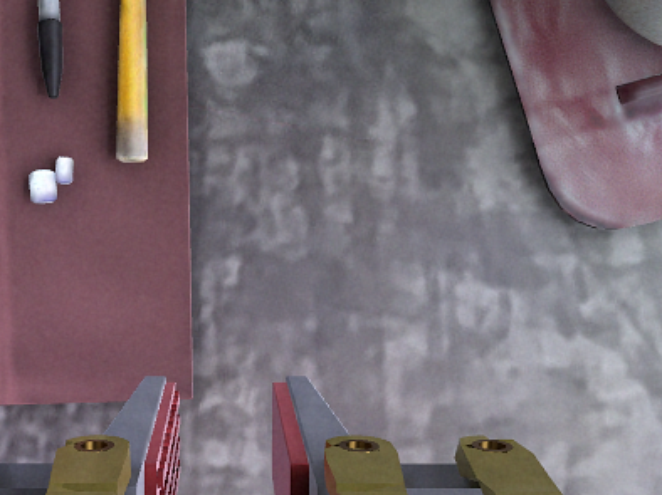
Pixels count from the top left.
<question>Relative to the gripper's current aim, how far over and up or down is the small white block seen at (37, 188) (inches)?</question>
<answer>Left: 2.5 inches / up: 1.9 inches</answer>
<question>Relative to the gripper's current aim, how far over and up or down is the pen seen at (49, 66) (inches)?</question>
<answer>Left: 2.4 inches / up: 3.5 inches</answer>
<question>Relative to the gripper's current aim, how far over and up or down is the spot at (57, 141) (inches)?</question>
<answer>Left: 2.3 inches / up: 2.5 inches</answer>
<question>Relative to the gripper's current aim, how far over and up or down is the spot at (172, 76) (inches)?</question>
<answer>Left: 0.7 inches / up: 3.4 inches</answer>
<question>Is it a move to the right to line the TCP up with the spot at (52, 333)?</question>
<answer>Nope</answer>
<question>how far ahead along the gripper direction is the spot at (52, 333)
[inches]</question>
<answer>4.7 inches</answer>
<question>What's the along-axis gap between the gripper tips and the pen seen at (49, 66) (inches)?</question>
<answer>5.1 inches</answer>
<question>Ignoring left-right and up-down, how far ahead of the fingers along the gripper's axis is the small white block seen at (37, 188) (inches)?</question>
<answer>4.8 inches</answer>
